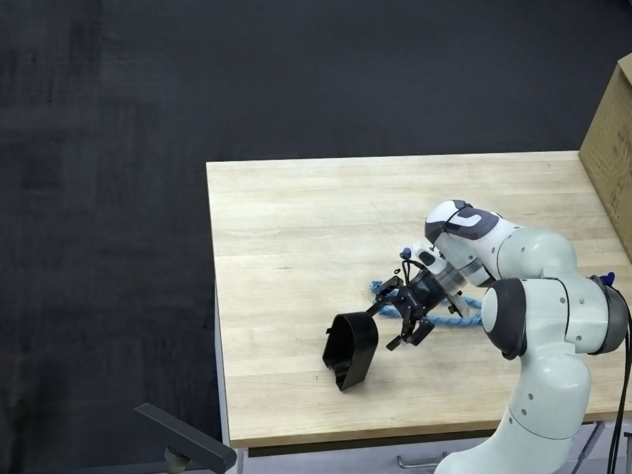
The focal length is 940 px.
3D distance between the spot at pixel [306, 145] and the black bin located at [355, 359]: 2.00 m
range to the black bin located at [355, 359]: 1.89 m
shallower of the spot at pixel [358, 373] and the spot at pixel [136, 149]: the spot at pixel [358, 373]
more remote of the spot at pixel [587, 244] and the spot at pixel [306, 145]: the spot at pixel [306, 145]
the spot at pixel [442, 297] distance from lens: 1.90 m
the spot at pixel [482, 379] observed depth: 2.02 m
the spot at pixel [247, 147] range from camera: 3.75 m
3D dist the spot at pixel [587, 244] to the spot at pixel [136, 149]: 1.97 m
